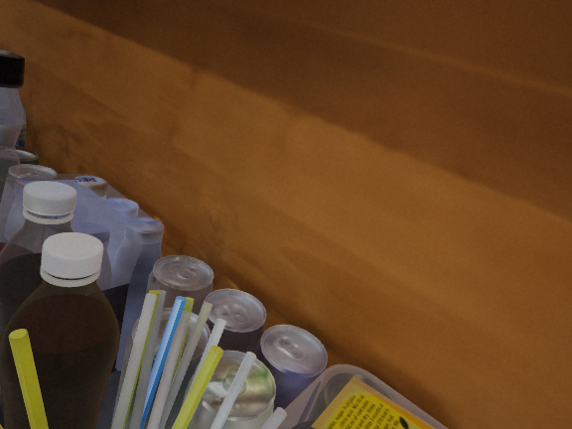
Q1. What depth would a depth sensor at the camera report for the container seen at <312, 399>? [cm]
A1. Roughly 23.3 cm.

Q2. Tell me how far into the scene the spot at <251, 415> sits, measured from the camera. [cm]
A2. Roughly 21.3 cm.

Q3. Along the viewing direction, how far away is the blue straw seen at <166, 338>? [cm]
A3. Roughly 20.1 cm.

Q4. Could you estimate how far the spot at <208, 286> is from the camera? [cm]
A4. Roughly 32.6 cm.

Q5. Need depth of the spot at <273, 391> from the camera. [cm]
A5. Roughly 23.4 cm.

Q6. Measure the straight-line distance from the spot at <231, 397> to the container seen at <312, 399>. [cm]
A6. Roughly 6.3 cm.

